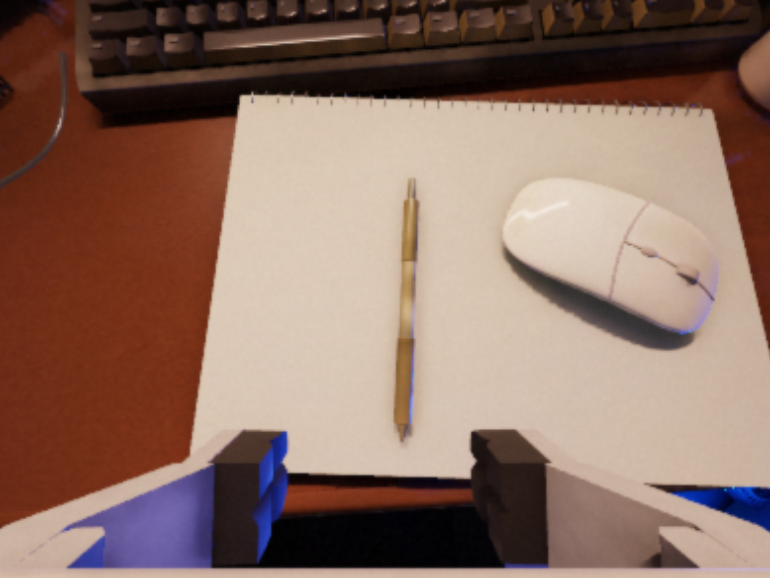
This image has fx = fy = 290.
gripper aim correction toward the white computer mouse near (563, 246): Right: 3.8 inches; up: 2.6 inches.
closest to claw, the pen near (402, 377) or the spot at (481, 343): The pen near (402, 377).
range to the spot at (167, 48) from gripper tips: 10.0 inches.
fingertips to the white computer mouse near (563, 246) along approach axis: 3.0 inches.
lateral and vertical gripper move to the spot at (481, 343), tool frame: Right: 2.2 inches; up: 0.6 inches.
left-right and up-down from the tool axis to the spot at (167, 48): Left: 5.1 inches; up: 7.7 inches.
